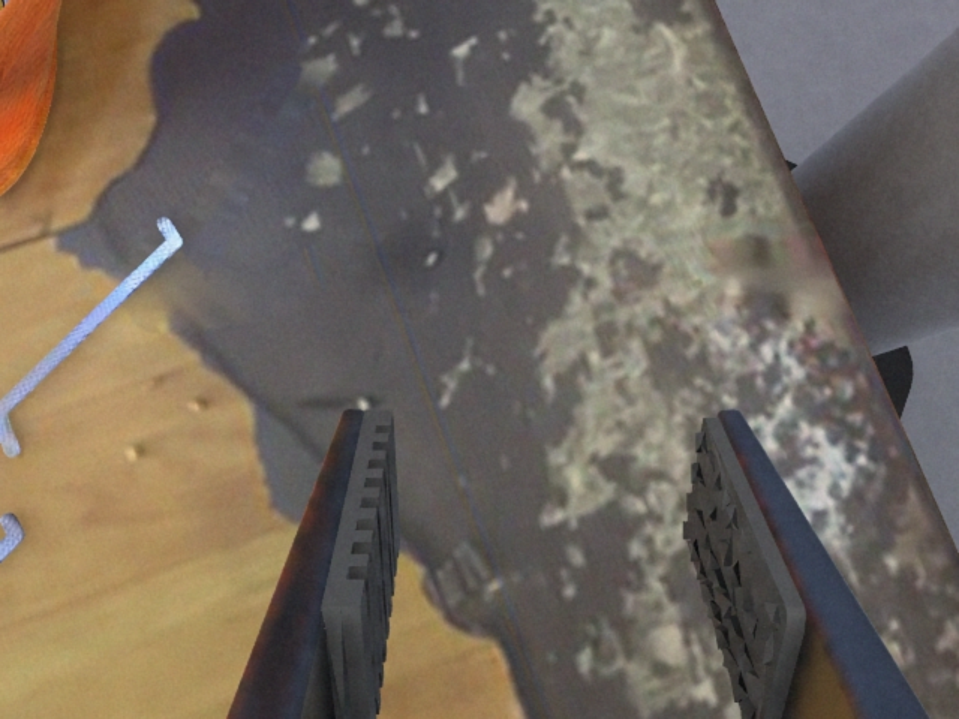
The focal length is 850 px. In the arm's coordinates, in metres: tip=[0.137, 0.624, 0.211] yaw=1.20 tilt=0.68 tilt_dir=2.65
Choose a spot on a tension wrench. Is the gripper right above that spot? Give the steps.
Tension wrench: at (14, 451)
Going straight down, the gripper lands at: (472, 493)
Gap right in the image ≈ -0.126 m
Gap up in the image ≈ 0.011 m
Image right, in the arm's axes = (cos(yaw), sin(yaw)) = (cos(1.20), sin(1.20)) = (0.362, 0.932)
Image up, in the arm's axes = (-sin(yaw), cos(yaw)) = (-0.932, 0.362)
Move = gap right · image right + gap up · image up = -0.126 · (0.362, 0.932) + 0.011 · (-0.932, 0.362) = (-0.056, -0.113) m
Target = tip + move = (0.137, 0.624) + (-0.056, -0.113) = (0.081, 0.511) m
Distance to move = √((-0.056)² + (-0.113)²) = 0.126 m
Lined up (within 0.02 m)? 0.126 ≥ 0.02, so no
